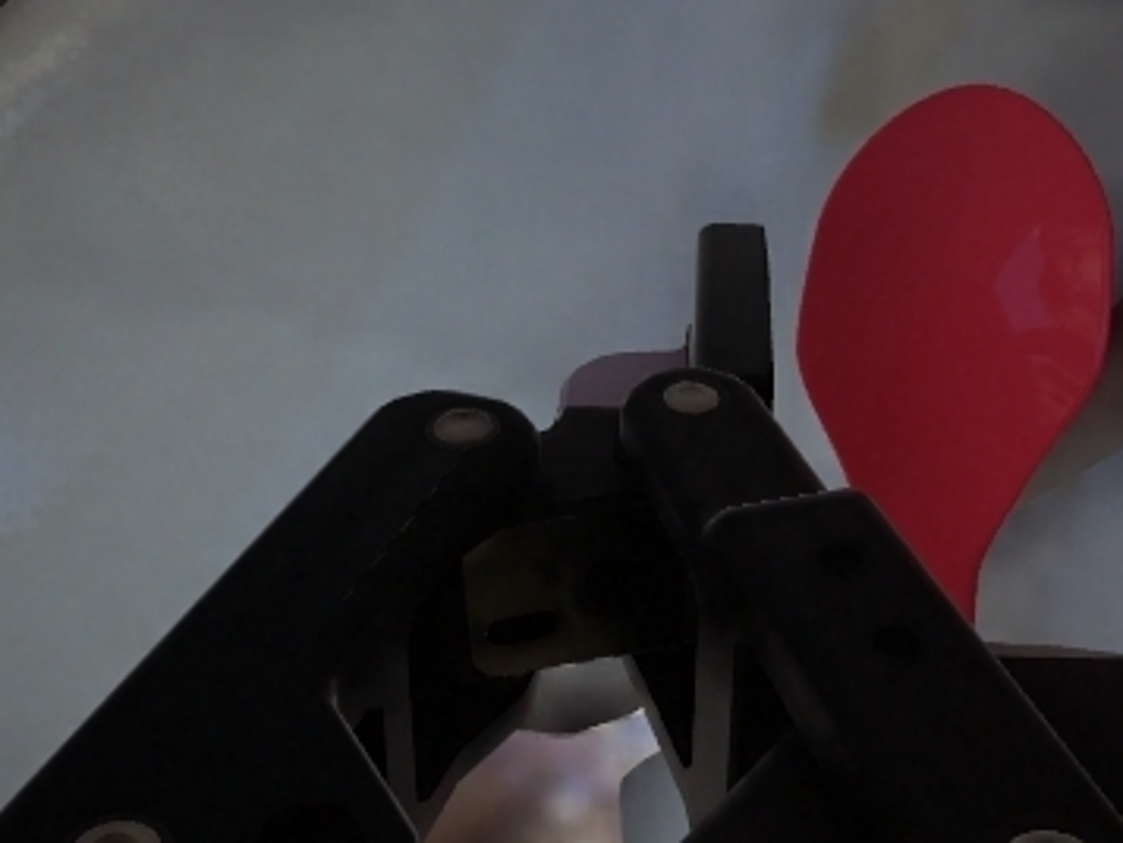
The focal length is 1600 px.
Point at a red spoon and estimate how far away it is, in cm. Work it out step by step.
Position in the image: (948, 404)
Edges: (808, 266), (1081, 403)
Apparent size = sqrt((1081 - 808)^2 + (403 - 266)^2) = 305 px
Actual size: about 3.6 cm
Distance from the camera = focal length * actual size / apparent size = 1600 * 3.6 / 305 = 18.9 cm
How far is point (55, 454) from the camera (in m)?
0.204
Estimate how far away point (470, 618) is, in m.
0.125
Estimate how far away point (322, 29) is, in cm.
17.8
